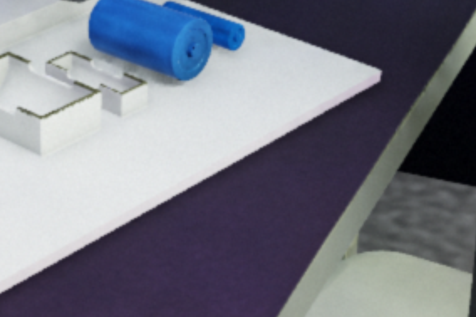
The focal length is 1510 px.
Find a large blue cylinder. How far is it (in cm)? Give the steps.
Position in the image: (141, 44)
Edge pixels: (90, 16), (209, 55)
Apparent size = sqrt((209 - 90)^2 + (55 - 16)^2) = 125 px
Physical size: about 6.5 cm
Depth = focal length * physical size / apparent size = 1510 * 6.5 / 125 = 78.5 cm
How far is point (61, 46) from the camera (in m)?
0.81
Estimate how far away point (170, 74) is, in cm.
76.2
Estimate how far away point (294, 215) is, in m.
0.67
